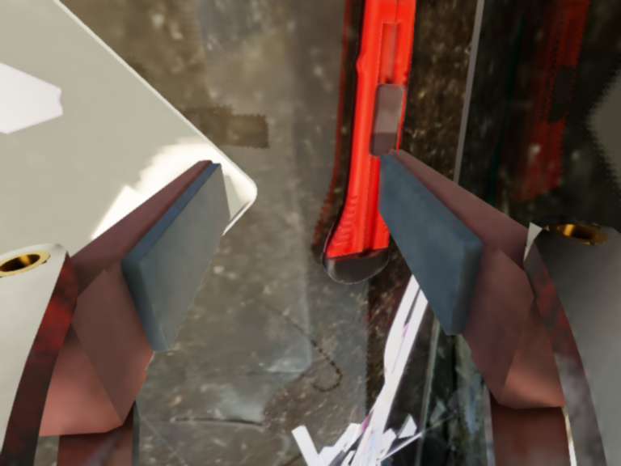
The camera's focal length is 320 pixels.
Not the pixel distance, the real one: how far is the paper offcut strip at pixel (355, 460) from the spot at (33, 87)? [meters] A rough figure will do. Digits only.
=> 0.33
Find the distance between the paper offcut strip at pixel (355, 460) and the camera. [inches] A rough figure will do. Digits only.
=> 11
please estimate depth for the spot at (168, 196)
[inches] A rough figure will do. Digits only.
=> 3
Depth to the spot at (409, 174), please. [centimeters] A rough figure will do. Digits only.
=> 8
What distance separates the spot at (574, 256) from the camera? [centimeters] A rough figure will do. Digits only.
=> 4
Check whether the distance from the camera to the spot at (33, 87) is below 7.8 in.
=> yes
